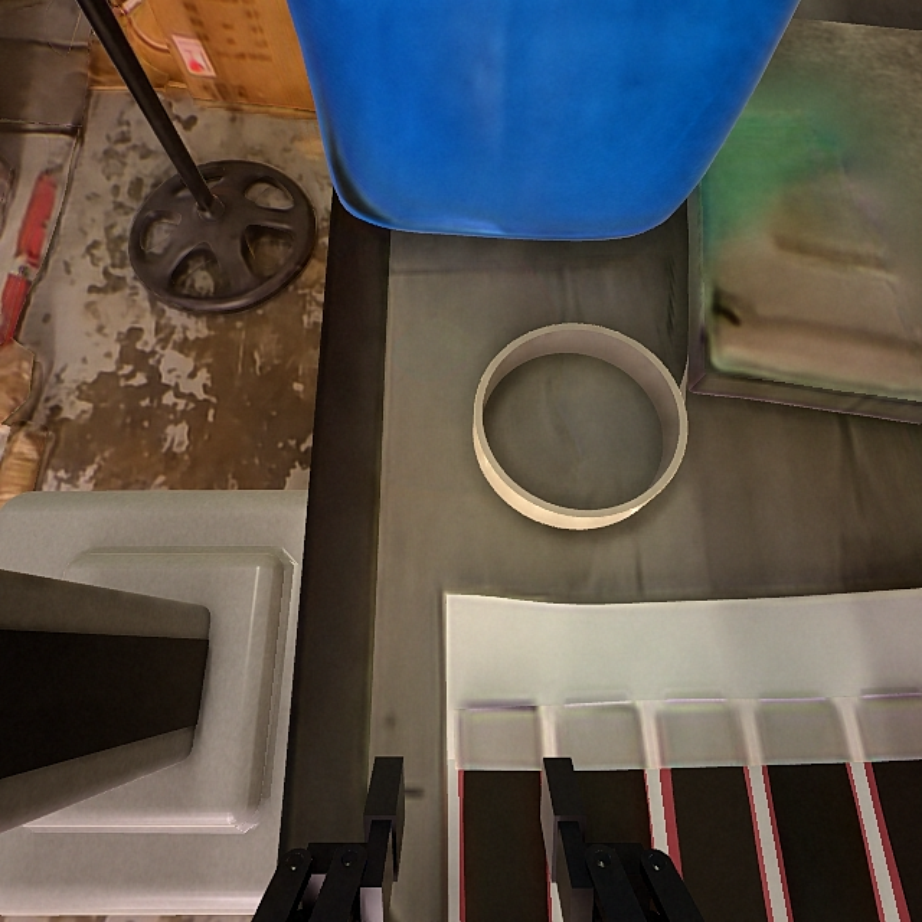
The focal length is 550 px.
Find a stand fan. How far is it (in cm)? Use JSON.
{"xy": [222, 218], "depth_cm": 120.0}
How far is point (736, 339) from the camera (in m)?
0.23
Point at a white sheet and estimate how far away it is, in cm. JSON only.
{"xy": [533, 661], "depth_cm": 19.8}
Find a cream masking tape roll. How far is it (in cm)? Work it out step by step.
Pixel: (504, 362)
Opposite edges: (474, 426), (687, 426)
Size in the image = 687 - 474 = 213 px
Actual size: about 8.3 cm
Distance from the camera = focal length * actual size / size in the image = 550 * 8.3 / 213 = 21.4 cm
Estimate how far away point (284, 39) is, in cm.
122.0
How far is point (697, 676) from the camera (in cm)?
19.7
